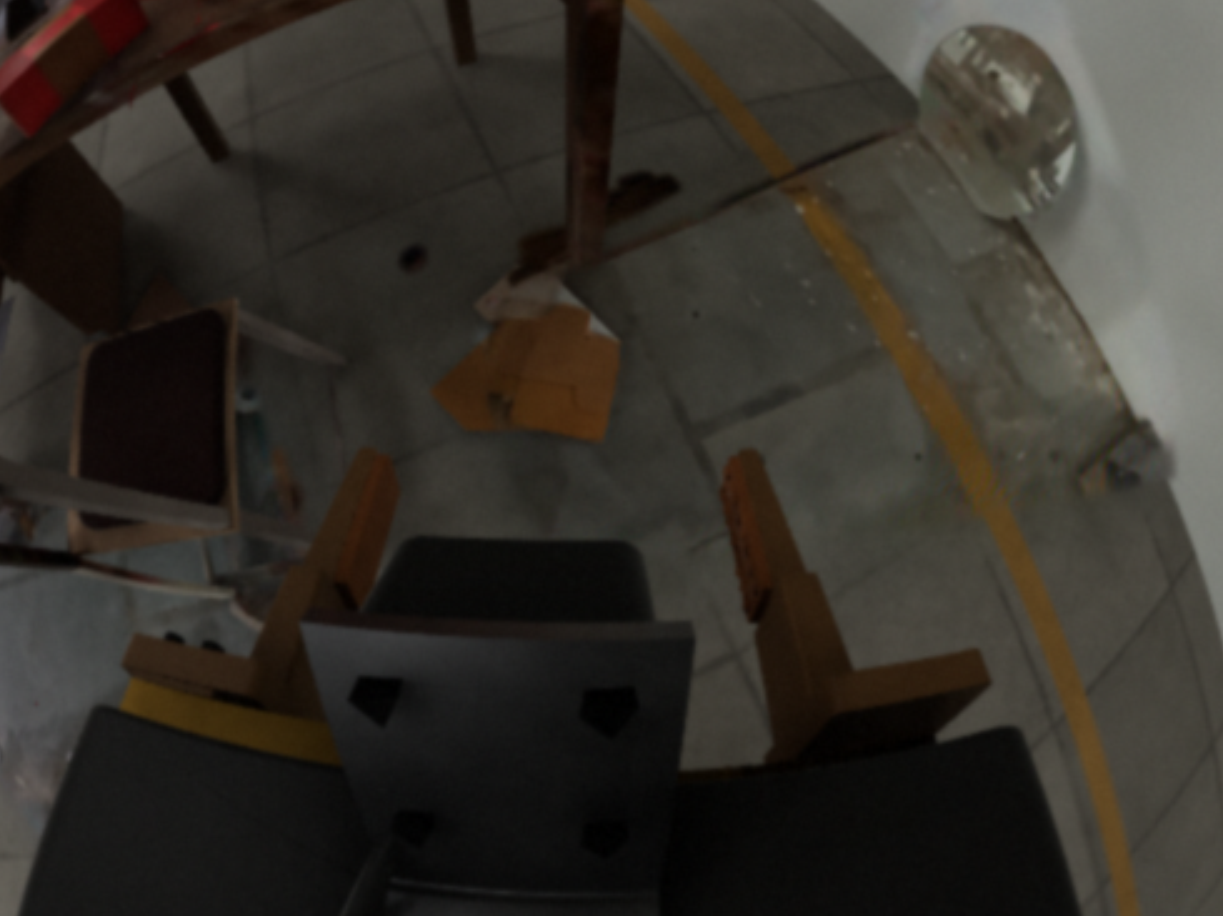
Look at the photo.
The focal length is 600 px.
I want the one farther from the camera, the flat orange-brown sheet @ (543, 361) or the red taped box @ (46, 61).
flat orange-brown sheet
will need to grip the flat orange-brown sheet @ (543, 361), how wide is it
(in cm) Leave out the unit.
30.0
